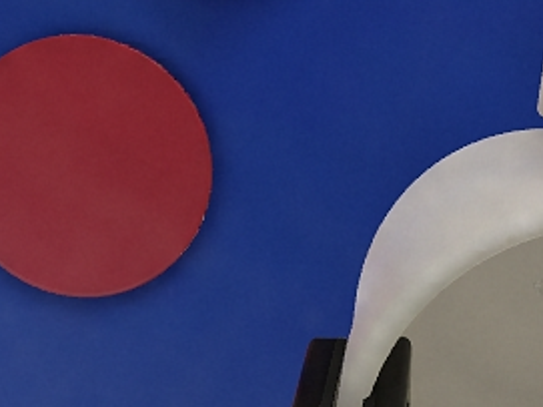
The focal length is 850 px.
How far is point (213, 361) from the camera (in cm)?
29.7
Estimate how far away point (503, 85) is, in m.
0.281
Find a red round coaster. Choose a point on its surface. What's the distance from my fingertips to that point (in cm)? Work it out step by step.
Where the fingertips would meet: pixel (359, 387), depth ≈ 15.9 cm
Red round coaster: pixel (103, 129), depth ≈ 28.6 cm
Forward = object depth - fingertip depth = 28.6 - 15.9 = 12.7 cm
Right of the fingertips ≈ -9.1 cm
Down from the fingertips ≈ -4.2 cm
Straight-line distance = √(forward² + right² + down²) = √(12.7² + (-9.1)² + (-4.2)²) = 16.2 cm
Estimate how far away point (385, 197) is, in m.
0.287
